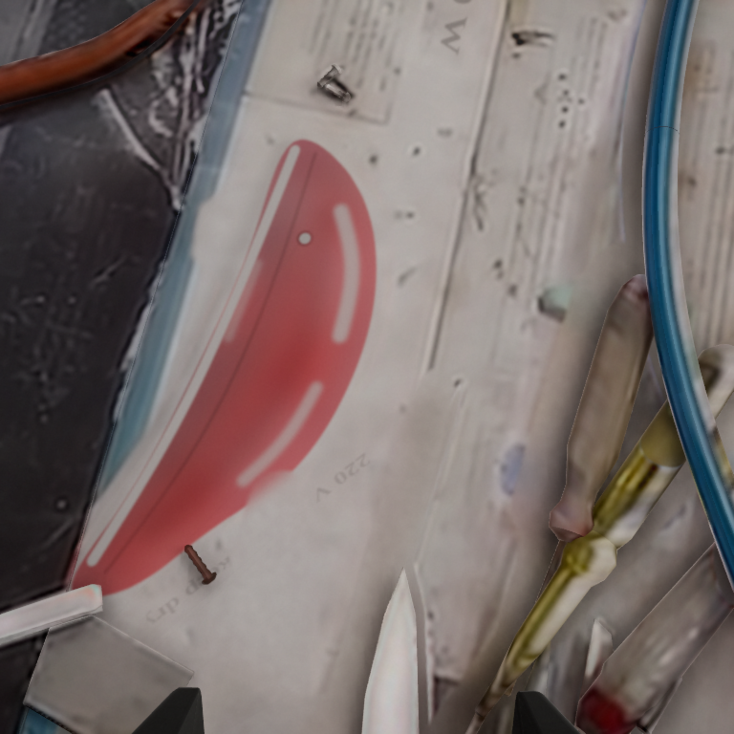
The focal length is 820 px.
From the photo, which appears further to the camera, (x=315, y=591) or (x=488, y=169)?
(x=488, y=169)

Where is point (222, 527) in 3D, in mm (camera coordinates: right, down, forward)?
(-43, 47, 241)

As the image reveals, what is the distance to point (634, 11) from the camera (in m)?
0.279

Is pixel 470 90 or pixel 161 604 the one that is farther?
pixel 470 90

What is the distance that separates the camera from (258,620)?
0.236 metres

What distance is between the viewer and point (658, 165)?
0.251 m

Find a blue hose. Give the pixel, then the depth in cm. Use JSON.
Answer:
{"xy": [701, 447], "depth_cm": 22.5}

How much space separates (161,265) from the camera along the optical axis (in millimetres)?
256

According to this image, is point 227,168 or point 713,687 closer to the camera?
point 713,687

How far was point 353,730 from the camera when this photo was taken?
23.0cm

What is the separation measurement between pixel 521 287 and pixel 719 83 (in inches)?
3.94

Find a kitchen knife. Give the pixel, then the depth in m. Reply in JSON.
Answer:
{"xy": [399, 654], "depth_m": 0.230}

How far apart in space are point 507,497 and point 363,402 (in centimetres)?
5.2

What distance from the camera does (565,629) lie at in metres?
0.237

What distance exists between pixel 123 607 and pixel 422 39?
0.671 feet

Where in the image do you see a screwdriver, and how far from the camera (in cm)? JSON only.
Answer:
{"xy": [587, 446], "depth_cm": 23.4}

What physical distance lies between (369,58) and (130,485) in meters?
0.158

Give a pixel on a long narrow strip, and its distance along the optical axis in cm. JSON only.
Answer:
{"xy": [14, 628], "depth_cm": 22.6}

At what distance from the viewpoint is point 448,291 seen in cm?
25.7

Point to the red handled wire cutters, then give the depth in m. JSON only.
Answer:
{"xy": [79, 63], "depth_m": 0.255}

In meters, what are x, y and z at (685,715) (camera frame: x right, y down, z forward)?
(0.091, 0.100, 0.233)

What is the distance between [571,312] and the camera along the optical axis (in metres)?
0.257
